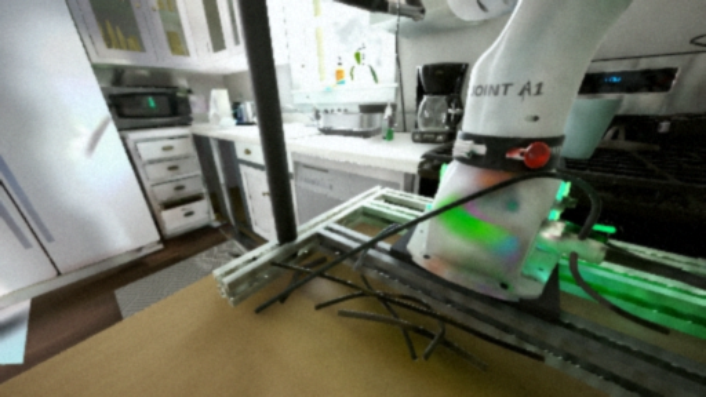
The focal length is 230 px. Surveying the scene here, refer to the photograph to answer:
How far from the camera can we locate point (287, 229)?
1.083ft

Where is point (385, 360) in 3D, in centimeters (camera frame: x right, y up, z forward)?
(3.1, -15.4, 22.0)

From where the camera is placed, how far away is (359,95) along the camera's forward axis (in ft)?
4.894

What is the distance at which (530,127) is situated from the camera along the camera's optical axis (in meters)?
0.249

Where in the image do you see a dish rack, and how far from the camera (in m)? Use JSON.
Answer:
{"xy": [374, 117], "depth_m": 1.104}

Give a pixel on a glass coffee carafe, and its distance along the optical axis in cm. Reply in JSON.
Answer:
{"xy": [433, 110], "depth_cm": 95.1}

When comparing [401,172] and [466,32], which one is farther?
[466,32]

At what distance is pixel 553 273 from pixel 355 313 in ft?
0.714

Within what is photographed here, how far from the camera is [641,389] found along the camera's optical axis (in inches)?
7.20

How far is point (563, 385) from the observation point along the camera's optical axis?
198mm

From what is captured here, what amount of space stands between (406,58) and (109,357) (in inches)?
57.84

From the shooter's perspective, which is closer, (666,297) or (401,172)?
(666,297)

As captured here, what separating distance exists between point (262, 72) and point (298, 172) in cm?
90.7

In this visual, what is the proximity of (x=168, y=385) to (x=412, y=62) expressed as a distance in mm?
1445

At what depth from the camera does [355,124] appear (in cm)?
112.1

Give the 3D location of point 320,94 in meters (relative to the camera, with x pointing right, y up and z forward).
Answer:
(-0.236, 0.759, 1.691)

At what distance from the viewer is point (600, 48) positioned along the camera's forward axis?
0.820m

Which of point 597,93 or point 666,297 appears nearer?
point 666,297

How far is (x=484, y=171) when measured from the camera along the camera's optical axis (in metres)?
0.269
